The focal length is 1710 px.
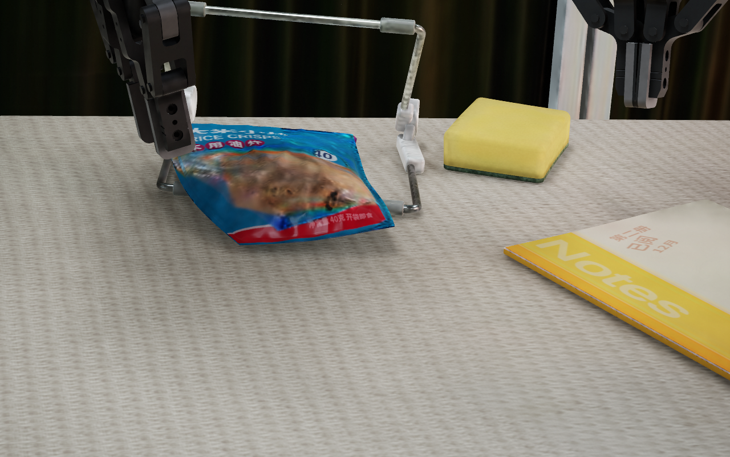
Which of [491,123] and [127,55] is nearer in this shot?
[127,55]

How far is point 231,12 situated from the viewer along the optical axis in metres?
1.082

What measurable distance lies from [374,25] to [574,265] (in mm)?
219

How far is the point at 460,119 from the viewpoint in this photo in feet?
3.837

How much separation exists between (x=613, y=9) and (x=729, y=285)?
0.619 ft

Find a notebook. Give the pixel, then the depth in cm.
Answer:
[686,252], 97.7 cm

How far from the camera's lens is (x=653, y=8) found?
3.226 feet

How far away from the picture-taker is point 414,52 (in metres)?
1.097

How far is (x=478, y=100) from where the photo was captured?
4.009 feet

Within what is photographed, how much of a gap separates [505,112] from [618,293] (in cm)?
30.0

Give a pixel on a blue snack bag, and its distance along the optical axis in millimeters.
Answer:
[272, 164], 1018 millimeters

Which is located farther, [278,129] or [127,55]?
[278,129]

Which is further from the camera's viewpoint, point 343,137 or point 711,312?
point 343,137

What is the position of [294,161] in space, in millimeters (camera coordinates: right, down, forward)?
(-42, -40, 1031)

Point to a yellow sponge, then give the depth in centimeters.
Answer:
(510, 144), 112.8 centimeters

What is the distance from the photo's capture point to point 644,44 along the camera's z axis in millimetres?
989

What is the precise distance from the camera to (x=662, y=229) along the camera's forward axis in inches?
39.72

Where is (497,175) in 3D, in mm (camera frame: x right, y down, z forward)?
(88, -35, 1136)

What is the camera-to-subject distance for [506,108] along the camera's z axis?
1.207 meters

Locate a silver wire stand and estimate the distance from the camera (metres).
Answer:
[409, 159], 1.129 metres

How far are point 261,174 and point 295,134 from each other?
0.113 m
